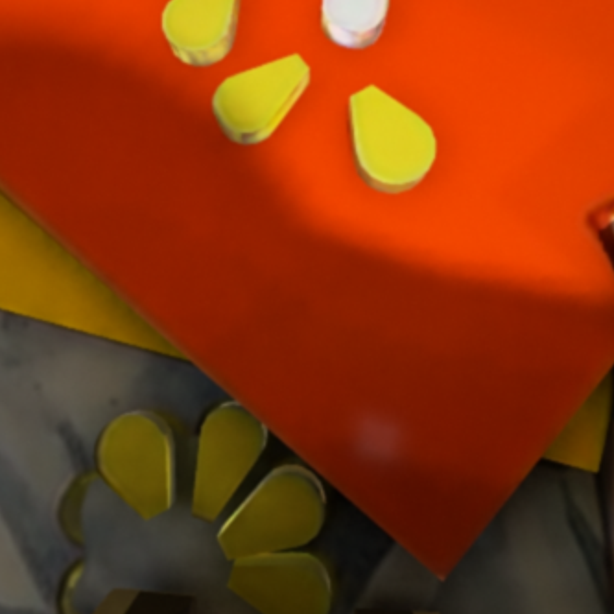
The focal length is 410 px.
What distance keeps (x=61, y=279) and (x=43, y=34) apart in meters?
0.047

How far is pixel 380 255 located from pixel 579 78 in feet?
0.159

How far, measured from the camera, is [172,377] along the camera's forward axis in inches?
3.26

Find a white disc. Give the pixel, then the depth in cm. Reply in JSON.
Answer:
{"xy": [347, 24], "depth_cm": 6.9}

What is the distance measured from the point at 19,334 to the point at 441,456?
0.278 feet

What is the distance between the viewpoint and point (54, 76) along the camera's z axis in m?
0.074

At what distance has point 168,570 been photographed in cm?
8.0

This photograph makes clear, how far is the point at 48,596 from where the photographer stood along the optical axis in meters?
0.080

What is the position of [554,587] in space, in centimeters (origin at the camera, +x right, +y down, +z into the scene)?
(4.5, 5.1, 7.9)

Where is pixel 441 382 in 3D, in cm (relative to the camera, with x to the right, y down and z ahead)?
(2.2, 1.2, 6.8)

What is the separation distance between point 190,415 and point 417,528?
4.5cm

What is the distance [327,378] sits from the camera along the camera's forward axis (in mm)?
68

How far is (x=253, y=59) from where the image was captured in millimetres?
73

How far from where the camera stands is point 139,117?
2.86 inches

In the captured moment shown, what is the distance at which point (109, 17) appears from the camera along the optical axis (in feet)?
0.245
